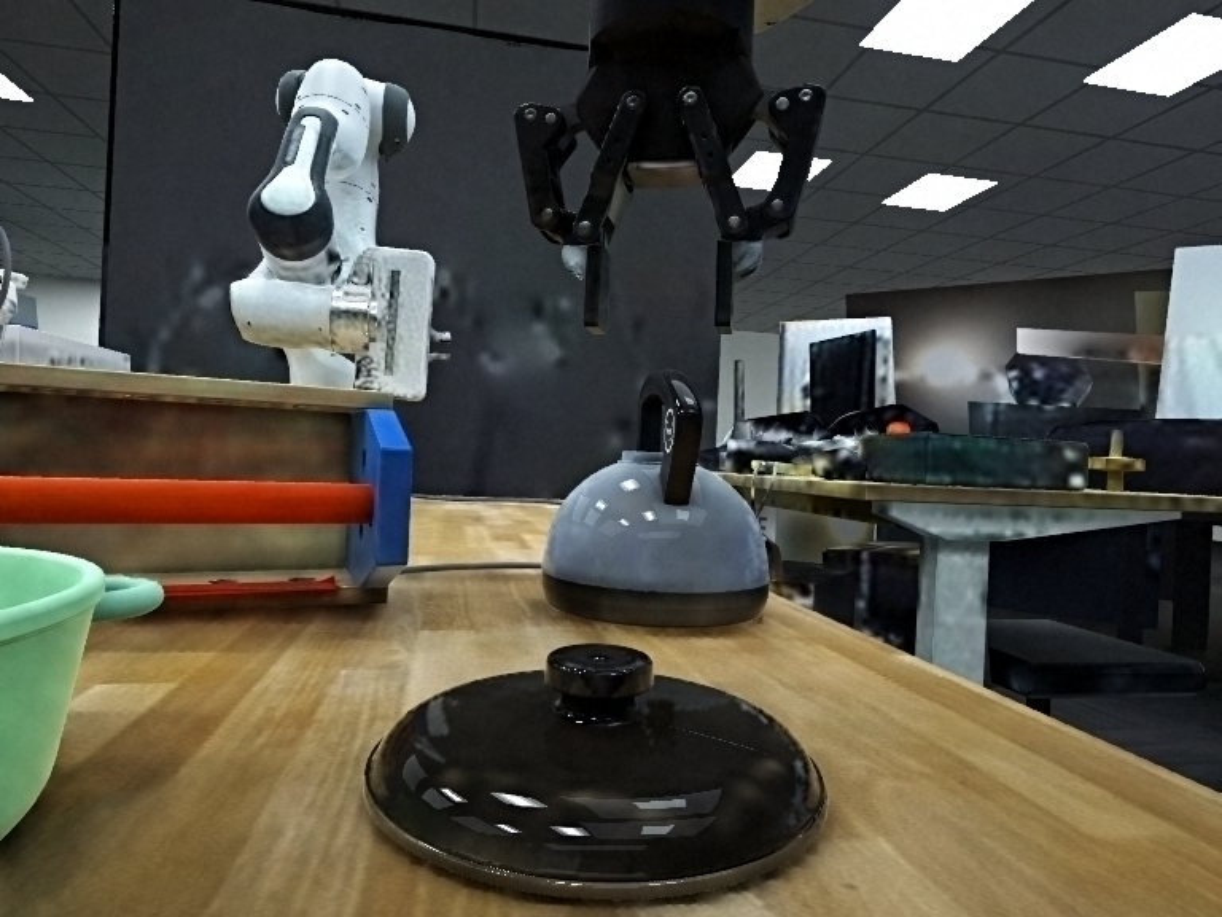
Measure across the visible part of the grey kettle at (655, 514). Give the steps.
Actual span ≈ 14.9 cm
Endpoints: (655, 371), (655, 626)
Apparent span = 626 - 371 = 255 px
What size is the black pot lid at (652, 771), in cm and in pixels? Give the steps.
Actual span ≈ 11.4 cm
Endpoints: (364, 771), (819, 771)
Apparent span = 819 - 364 = 455 px
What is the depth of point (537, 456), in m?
2.190
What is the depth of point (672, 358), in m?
2.272
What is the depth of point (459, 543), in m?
0.729
